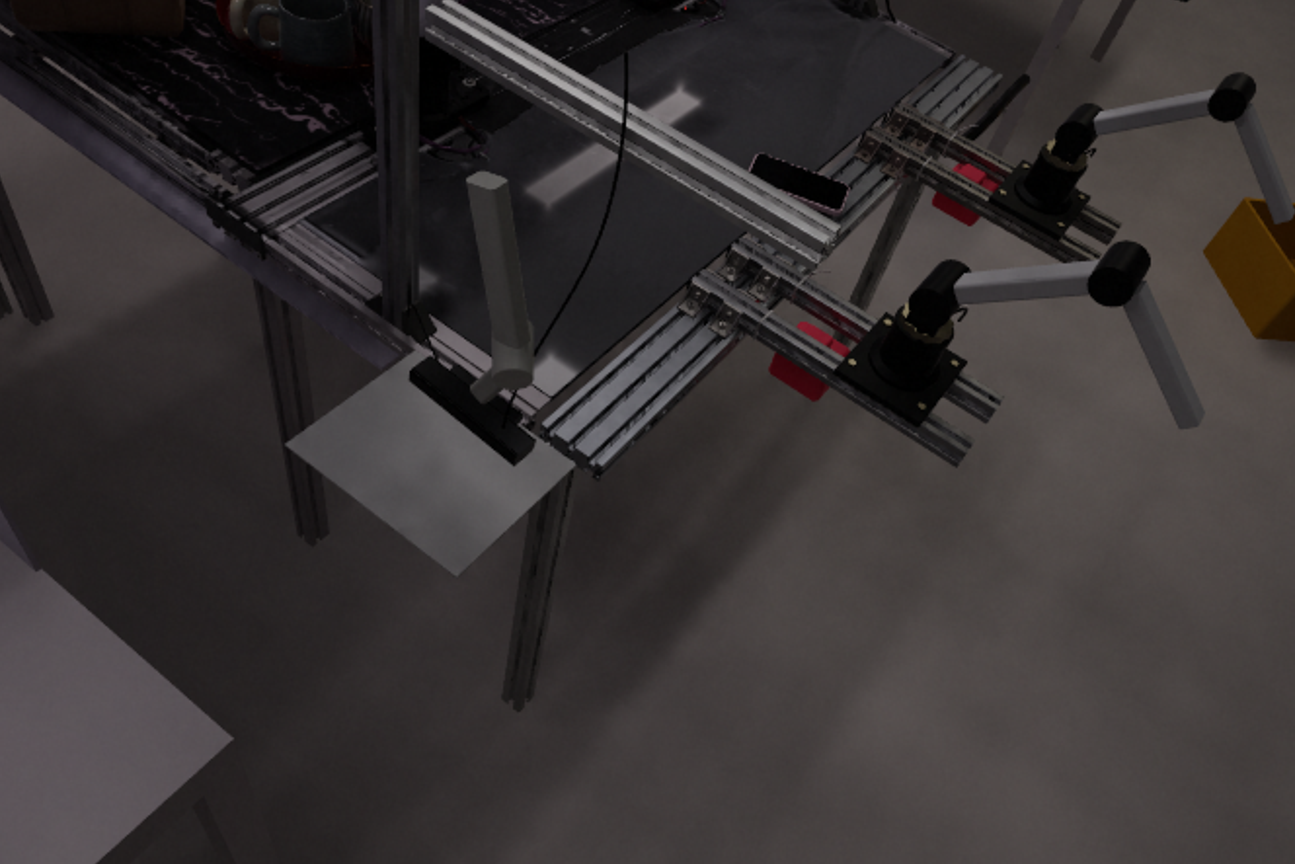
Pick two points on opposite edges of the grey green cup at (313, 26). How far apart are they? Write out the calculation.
True size ~ 13.8 cm
Opposite edges: (247, 26), (351, 26)
Apparent size = 351 - 247 = 104 px
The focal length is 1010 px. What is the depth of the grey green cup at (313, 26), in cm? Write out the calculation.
Distance from the camera = focal length * true size / apparent size = 1010 * 13.8 / 104 = 134.0 cm
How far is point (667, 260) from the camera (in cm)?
135.4
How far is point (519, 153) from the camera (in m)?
1.44
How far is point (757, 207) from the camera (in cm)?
77.5
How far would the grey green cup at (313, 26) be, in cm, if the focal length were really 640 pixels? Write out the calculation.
Distance from the camera = focal length * true size / apparent size = 640 * 13.8 / 104 = 84.9 cm
